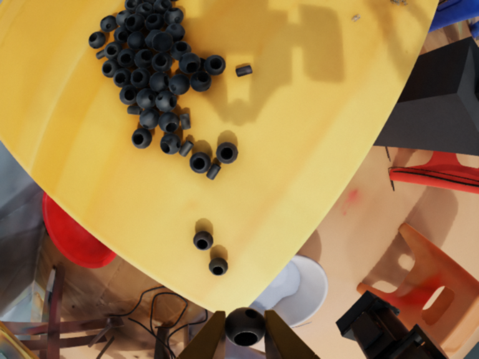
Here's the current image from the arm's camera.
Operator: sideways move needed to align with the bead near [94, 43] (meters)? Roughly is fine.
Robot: left 0.14 m
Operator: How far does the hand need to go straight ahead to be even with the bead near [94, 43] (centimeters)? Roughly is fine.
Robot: 9 cm
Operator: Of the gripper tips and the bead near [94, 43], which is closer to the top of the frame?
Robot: the bead near [94, 43]
